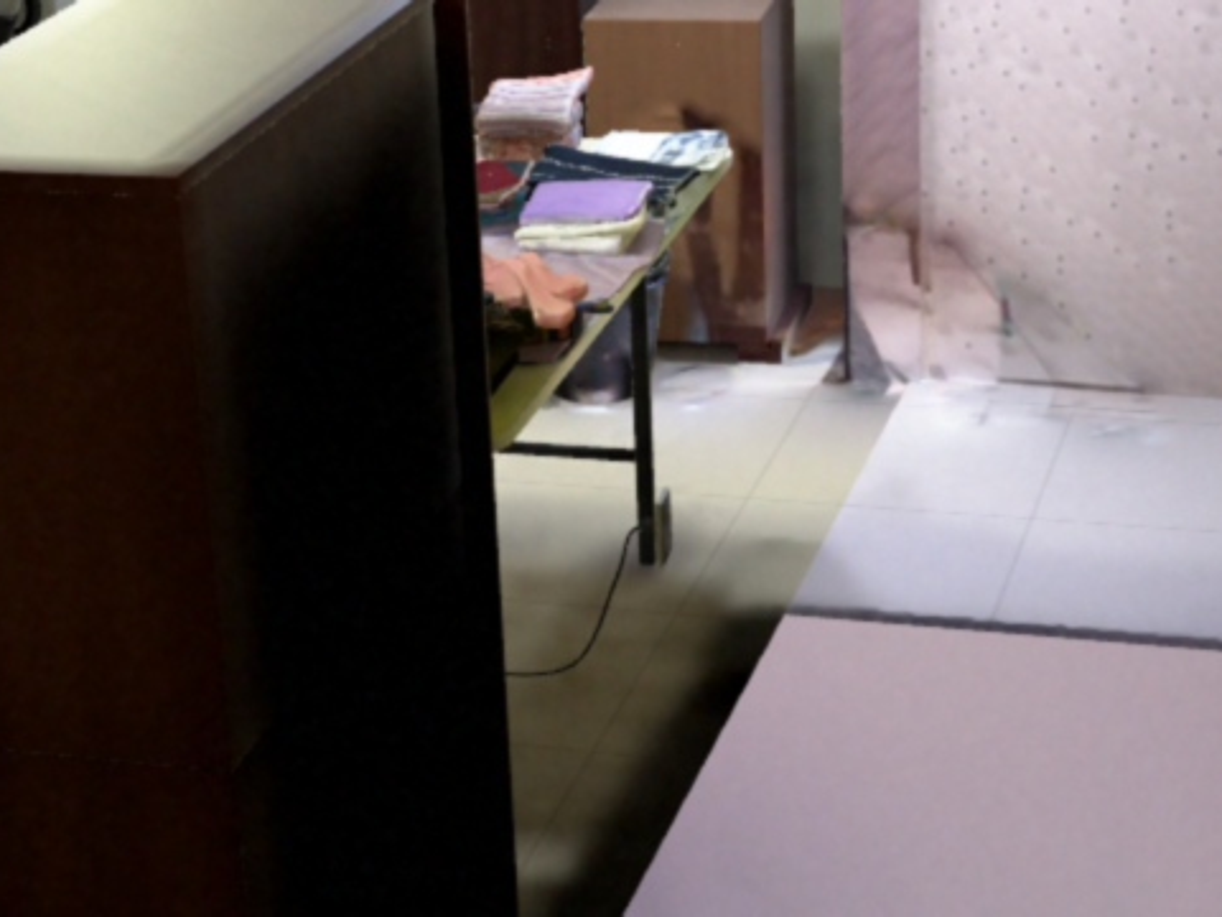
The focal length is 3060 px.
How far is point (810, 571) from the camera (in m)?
5.47
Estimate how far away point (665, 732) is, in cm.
491.6
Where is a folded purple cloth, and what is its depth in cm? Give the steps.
Location: (622, 199)
Edges: (524, 205), (646, 200)
Size in the image = √((646 - 524)² + (205 - 200)²) = 122 px
True size ≈ 20.1 cm
Distance from the camera = focal length × true size / size in the image = 3060 × 20.1 / 122 = 504.1 cm
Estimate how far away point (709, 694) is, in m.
5.04
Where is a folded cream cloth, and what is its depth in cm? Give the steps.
Location: (591, 238)
Edges: (535, 249), (641, 227)
Size in the image = √((641 - 535)² + (249 - 227)²) = 108 px
True size ≈ 17.9 cm
Distance from the camera = focal length × true size / size in the image = 3060 × 17.9 / 108 = 507.2 cm
